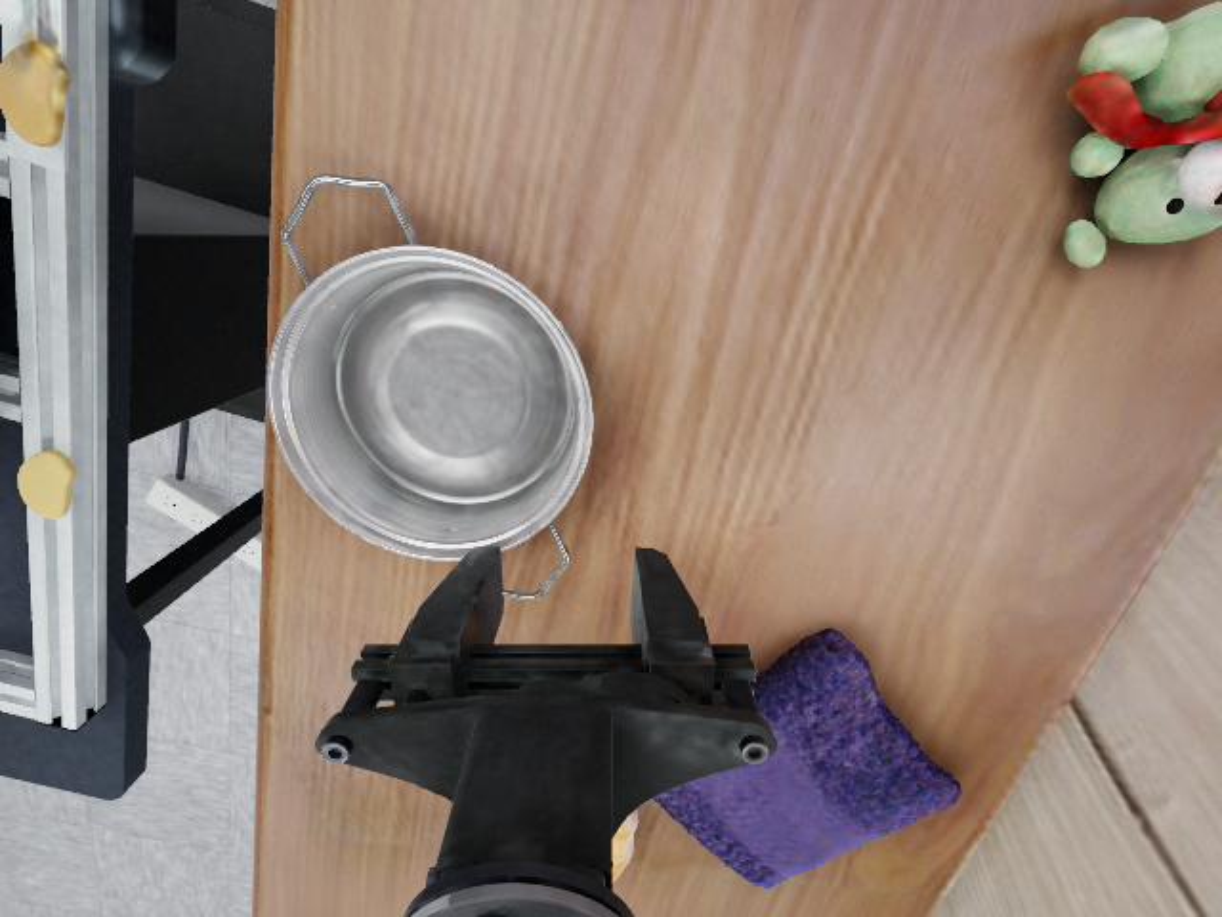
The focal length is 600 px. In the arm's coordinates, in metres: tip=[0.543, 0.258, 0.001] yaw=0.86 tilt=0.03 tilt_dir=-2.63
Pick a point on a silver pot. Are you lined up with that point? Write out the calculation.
Silver pot: pixel (361, 363)
Where the gripper would land: (577, 519)
Error right in the picture ~ -0.074 m
Error up in the picture ~ 0.060 m
Picture right, in the arm's axes = (cos(yaw), sin(yaw)) = (cos(0.86), sin(0.86)) = (0.652, 0.758)
Picture up, in the arm's axes = (-sin(yaw), cos(yaw)) = (-0.758, 0.652)
Move = error right * picture right + error up * picture up = -0.074 * (0.652, 0.758) + 0.060 * (-0.758, 0.652) = (-0.094, -0.017) m
Goal = tip + move = (0.543, 0.258) + (-0.094, -0.017) = (0.449, 0.241) m
Length of the move = sqrt((-0.094)**2 + (-0.017)**2) = 0.096 m
Lined up (within 0.02 m)? 0.096 >= 0.02, so no
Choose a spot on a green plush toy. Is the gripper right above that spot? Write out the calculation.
Green plush toy: pixel (1161, 182)
Where the gripper would land: (577, 519)
Error right in the picture ~ 0.164 m
Error up in the picture ~ 0.115 m
Picture right, in the arm's axes = (cos(yaw), sin(yaw)) = (cos(0.86), sin(0.86)) = (0.652, 0.758)
Picture up, in the arm's axes = (-sin(yaw), cos(yaw)) = (-0.758, 0.652)
Move = error right * picture right + error up * picture up = 0.164 * (0.652, 0.758) + 0.115 * (-0.758, 0.652) = (0.020, 0.199) m
Goal = tip + move = (0.543, 0.258) + (0.020, 0.199) = (0.563, 0.457) m
Length of the move = sqrt(0.020**2 + 0.199**2) = 0.200 m
Lined up (within 0.02 m)? 0.200 >= 0.02, so no
